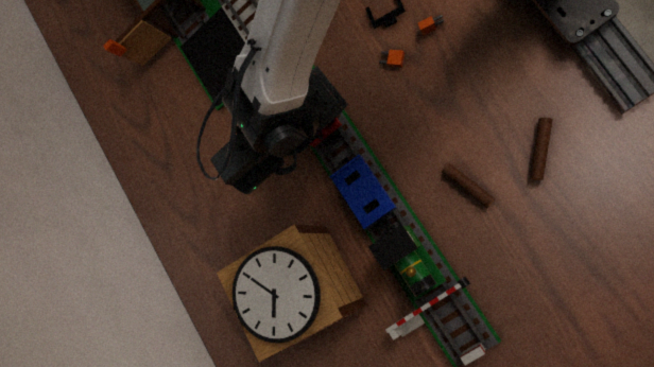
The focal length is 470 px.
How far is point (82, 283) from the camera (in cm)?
68.6
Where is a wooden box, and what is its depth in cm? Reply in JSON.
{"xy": [343, 296], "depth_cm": 66.7}
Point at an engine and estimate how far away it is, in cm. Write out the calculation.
Pixel: (401, 250)
Edges: (384, 230), (426, 292)
Apparent size = √((426 − 384)² + (292 − 230)²) = 75 px
Actual size ≈ 10.9 cm
Depth = focal length × actual size ÷ apparent size = 470 × 10.9 ÷ 75 = 68.3 cm
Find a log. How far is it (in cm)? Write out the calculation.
Pixel: (475, 193)
Edges: (444, 167), (491, 203)
Apparent size = √((491 − 444)² + (203 − 167)²) = 59 px
Actual size ≈ 8.5 cm
Depth = focal length × actual size ÷ apparent size = 470 × 8.5 ÷ 59 = 67.7 cm
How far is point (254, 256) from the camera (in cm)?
65.9
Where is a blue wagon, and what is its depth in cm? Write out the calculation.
Pixel: (365, 193)
Edges: (341, 160), (386, 228)
Apparent size = √((386 − 341)² + (228 − 160)²) = 82 px
Actual size ≈ 12.6 cm
Depth = focal length × actual size ÷ apparent size = 470 × 12.6 ÷ 82 = 72.2 cm
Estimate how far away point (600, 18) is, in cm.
59.8
